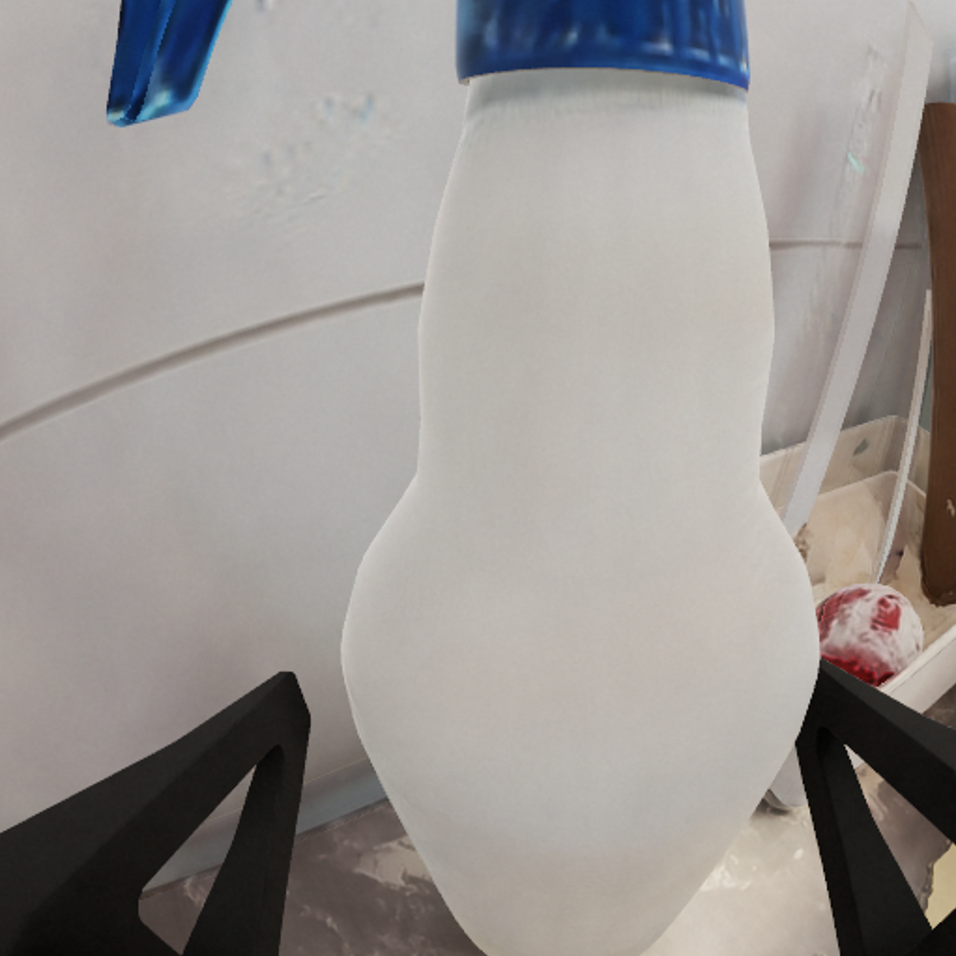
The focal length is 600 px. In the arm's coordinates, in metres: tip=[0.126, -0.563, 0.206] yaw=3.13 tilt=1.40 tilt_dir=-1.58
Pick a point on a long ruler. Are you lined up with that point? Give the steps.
Long ruler: pixel (913, 98)
Going straight down, the gripper lands at: (551, 888)
Gap right in the picture: about 0.144 m
Gap up in the picture: about 0.157 m
Picture right, in the arm's axes = (cos(yaw), sin(yaw)) = (cos(3.13), sin(3.13)) = (-1.000, 0.012)
Picture up, in the arm's axes = (-sin(yaw), cos(yaw)) = (-0.012, -1.000)
Move = gap right * picture right + gap up * picture up = 0.144 * (-1.000, 0.012) + 0.157 * (-0.012, -1.000) = (-0.146, -0.155) m
Target = tip + move = (0.126, -0.563) + (-0.146, -0.155) = (-0.020, -0.718) m
Length of the move = sqrt((-0.146)^2 + (-0.155)^2) = 0.213 m
Lined up (within 0.02 m)? 0.213 >= 0.02, so no
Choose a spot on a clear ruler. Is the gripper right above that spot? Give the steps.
Clear ruler: pixel (917, 403)
Going straight down, the gripper lands at: (551, 888)
Gap right in the picture: about 0.175 m
Gap up in the picture: about 0.151 m
Picture right, in the arm's axes = (cos(yaw), sin(yaw)) = (cos(3.13), sin(3.13)) = (-1.000, 0.012)
Picture up, in the arm's axes = (-sin(yaw), cos(yaw)) = (-0.012, -1.000)
Move = gap right * picture right + gap up * picture up = 0.175 * (-1.000, 0.012) + 0.151 * (-0.012, -1.000) = (-0.177, -0.149) m
Target = tip + move = (0.126, -0.563) + (-0.177, -0.149) = (-0.051, -0.712) m
Length of the move = sqrt((-0.177)^2 + (-0.149)^2) = 0.231 m
Lined up (within 0.02 m)? 0.231 >= 0.02, so no
